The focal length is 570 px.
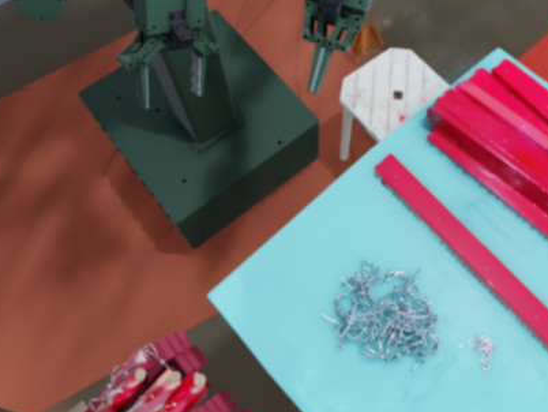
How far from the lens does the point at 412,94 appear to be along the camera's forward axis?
1.622 m

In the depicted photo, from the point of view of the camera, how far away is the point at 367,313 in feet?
2.842

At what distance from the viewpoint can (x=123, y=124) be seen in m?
1.803

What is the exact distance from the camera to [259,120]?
69.94 inches

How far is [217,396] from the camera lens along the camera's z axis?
108.3 centimetres

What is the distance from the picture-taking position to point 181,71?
140.5 cm

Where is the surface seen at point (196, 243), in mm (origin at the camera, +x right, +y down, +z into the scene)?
(-245, 117, 1890)

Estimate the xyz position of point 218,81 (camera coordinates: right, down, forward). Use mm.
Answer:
(-147, -340, 1537)

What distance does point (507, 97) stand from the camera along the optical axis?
38.57 inches

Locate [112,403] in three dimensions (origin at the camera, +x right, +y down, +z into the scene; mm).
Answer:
(-289, 353, 1090)

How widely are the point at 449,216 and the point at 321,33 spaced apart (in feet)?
1.176

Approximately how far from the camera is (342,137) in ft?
6.238

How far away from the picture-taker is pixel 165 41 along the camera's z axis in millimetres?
817

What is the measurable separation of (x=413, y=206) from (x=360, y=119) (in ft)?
2.388

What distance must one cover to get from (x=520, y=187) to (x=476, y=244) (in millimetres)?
130
